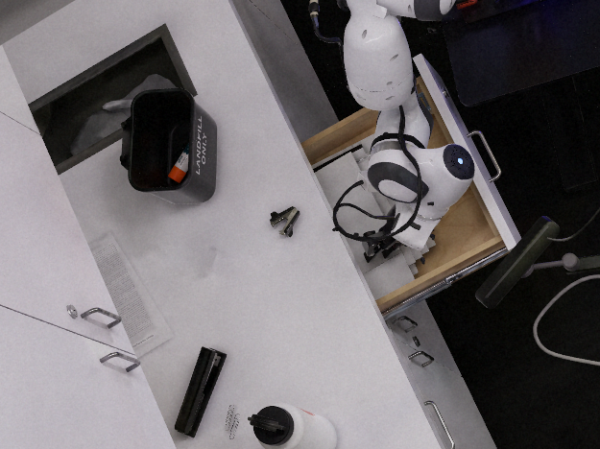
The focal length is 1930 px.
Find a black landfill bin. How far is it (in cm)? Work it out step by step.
Location: (155, 114)
Opposite edges: (167, 201), (170, 88)
Span in pixels = sqrt((170 - 167)^2 + (201 - 88)^2) = 113 px
Physical span: about 21.4 cm
Distance = focal length * physical span / span in pixels = 1930 * 21.4 / 113 = 365.5 cm
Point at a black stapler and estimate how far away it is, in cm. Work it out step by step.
Location: (197, 399)
Opposite edges: (183, 433), (214, 349)
Span in pixels = sqrt((214 - 183)^2 + (433 - 349)^2) = 90 px
Physical span: about 16.7 cm
Distance = focal length * physical span / span in pixels = 1930 * 16.7 / 90 = 358.1 cm
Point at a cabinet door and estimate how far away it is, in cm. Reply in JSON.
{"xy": [60, 410], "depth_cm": 272.9}
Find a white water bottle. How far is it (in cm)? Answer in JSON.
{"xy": [275, 432], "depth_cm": 330.0}
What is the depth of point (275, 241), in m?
3.609
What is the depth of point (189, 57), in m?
3.723
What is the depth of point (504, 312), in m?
4.332
